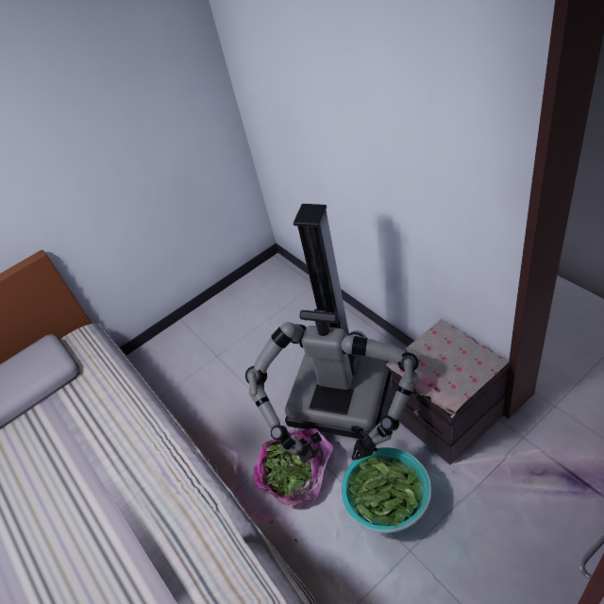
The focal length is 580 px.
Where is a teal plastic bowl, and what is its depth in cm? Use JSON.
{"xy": [402, 466], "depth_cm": 273.8}
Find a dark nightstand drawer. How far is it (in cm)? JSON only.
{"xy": [437, 422], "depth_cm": 268.7}
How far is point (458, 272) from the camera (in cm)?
258.5
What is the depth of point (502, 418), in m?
2.96
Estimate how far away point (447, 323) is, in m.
2.86
